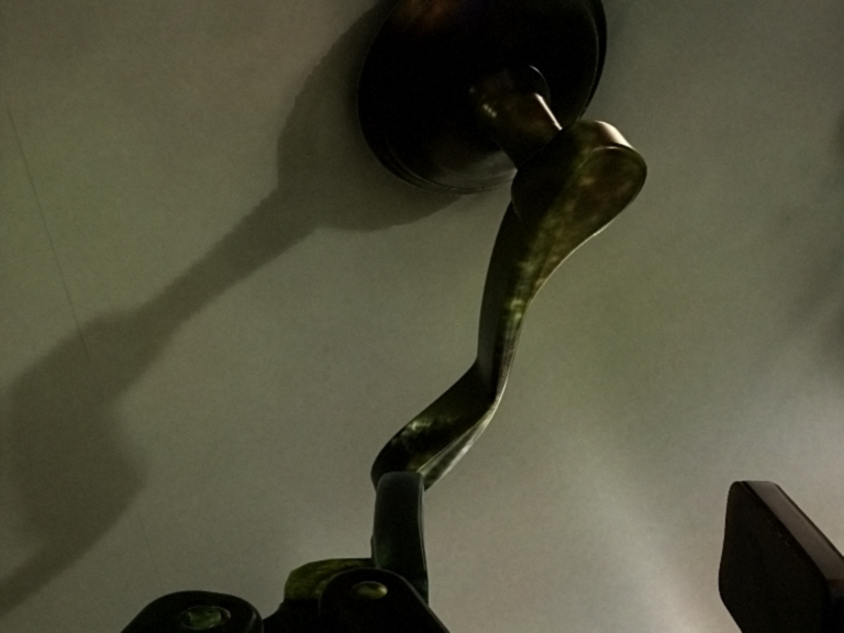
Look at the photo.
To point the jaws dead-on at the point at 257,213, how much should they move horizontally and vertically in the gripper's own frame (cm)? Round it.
Left 7 centimeters, up 4 centimeters

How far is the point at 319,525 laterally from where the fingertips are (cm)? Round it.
Left 6 centimeters

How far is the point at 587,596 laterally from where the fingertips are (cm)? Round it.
Right 6 centimeters

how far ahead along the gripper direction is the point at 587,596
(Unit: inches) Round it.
~12 inches

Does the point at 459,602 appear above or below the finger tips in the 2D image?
Below

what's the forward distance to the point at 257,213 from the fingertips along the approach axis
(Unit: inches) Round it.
~4 inches

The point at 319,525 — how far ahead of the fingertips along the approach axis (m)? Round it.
~0.19 meters

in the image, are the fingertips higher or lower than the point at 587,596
Higher

